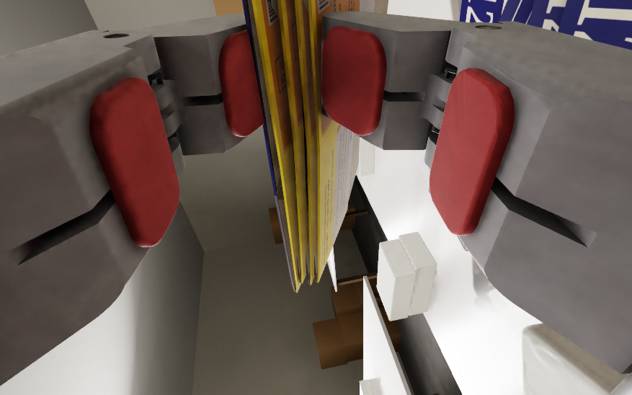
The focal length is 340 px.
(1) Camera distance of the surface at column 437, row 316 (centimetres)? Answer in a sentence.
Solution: The surface at column 437, row 316 lies at roughly 93.9 centimetres from the camera.
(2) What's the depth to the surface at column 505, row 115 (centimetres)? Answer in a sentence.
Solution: From where the picture was taken, the surface at column 505, row 115 is about 5.3 centimetres away.
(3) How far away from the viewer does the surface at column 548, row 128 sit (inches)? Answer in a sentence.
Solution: In this image, the depth of the surface at column 548, row 128 is roughly 1.9 inches.
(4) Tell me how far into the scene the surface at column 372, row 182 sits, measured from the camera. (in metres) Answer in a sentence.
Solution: The range from the camera to the surface at column 372, row 182 is 1.327 metres.
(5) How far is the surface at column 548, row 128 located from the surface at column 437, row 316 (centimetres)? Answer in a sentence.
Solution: A string stretched from the surface at column 548, row 128 to the surface at column 437, row 316 would measure 99.9 centimetres.
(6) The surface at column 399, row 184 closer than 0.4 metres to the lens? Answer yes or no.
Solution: no
